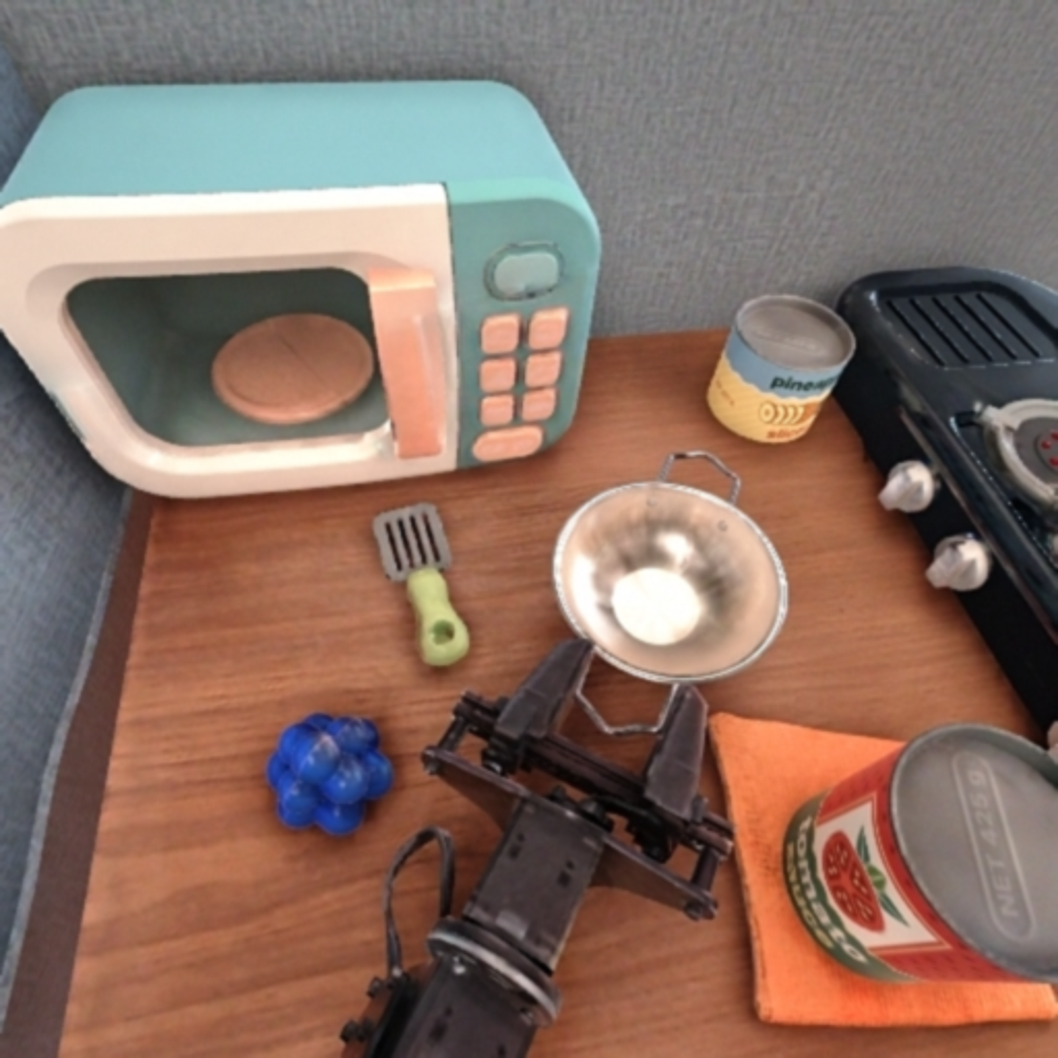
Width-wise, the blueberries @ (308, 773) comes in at 4.7cm.
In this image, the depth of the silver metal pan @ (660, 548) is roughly 30.9cm.
